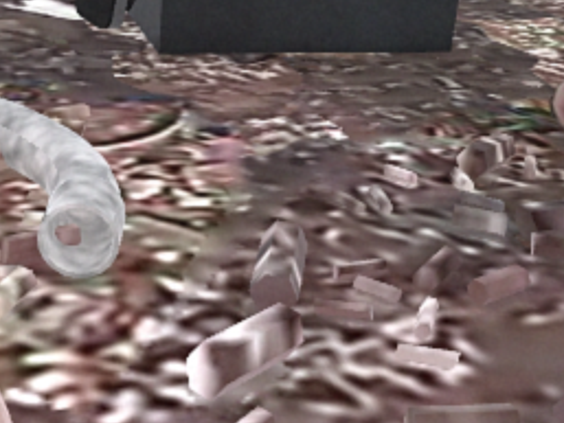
What's the difference between how far point x=314, y=5 is and how far the white curved pipe bend located at x=64, y=172 is from the camera? Reply in plain English.
Answer:
It's 18.4 centimeters farther away.
Determine whether point x=110, y=204 is positioned farther from the camera than point x=361, y=47.
Answer:
nope
Is the distance from the camera to point x=60, y=132 greater than the distance to point x=358, y=38?
Answer:
nope
